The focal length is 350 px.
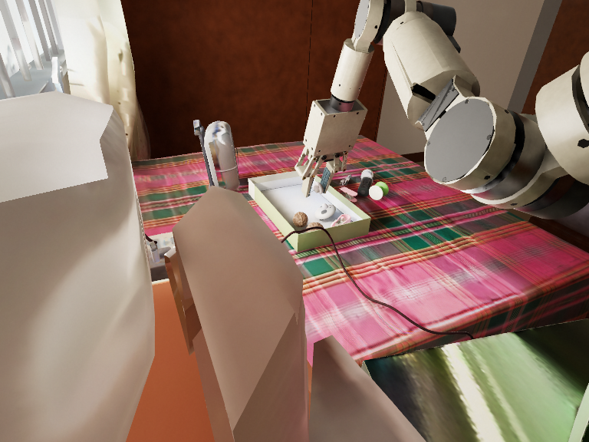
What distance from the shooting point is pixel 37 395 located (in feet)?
0.238

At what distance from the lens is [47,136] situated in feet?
0.330

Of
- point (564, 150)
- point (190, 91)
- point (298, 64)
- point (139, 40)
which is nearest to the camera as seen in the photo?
point (564, 150)

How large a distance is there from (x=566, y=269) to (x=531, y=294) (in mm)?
116

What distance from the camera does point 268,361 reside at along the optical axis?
5.9 centimetres

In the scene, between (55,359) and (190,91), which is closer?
(55,359)

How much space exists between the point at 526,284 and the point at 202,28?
155.0 centimetres

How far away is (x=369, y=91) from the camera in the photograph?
6.625ft

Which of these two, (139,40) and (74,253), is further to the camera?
(139,40)

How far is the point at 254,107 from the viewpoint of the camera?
1786 mm

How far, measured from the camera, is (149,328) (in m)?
0.118

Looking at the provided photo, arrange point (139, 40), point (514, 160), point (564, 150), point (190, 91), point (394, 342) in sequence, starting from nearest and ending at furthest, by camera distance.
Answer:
1. point (564, 150)
2. point (514, 160)
3. point (394, 342)
4. point (139, 40)
5. point (190, 91)

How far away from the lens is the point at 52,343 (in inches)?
3.05

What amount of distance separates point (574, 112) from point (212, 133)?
0.617 metres

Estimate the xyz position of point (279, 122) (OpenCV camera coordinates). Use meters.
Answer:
(-0.081, -0.531, 1.882)

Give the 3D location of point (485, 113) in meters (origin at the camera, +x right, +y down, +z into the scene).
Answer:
(0.152, -0.085, 0.278)

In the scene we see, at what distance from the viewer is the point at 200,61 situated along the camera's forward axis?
1.580 metres

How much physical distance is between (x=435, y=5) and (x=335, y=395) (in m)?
0.503

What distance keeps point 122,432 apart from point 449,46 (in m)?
0.401

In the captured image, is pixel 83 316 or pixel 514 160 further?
pixel 514 160

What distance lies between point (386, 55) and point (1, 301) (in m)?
0.435

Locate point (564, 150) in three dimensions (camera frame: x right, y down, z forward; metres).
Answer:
(0.192, -0.050, 0.249)

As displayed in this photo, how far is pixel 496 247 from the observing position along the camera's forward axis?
0.646m
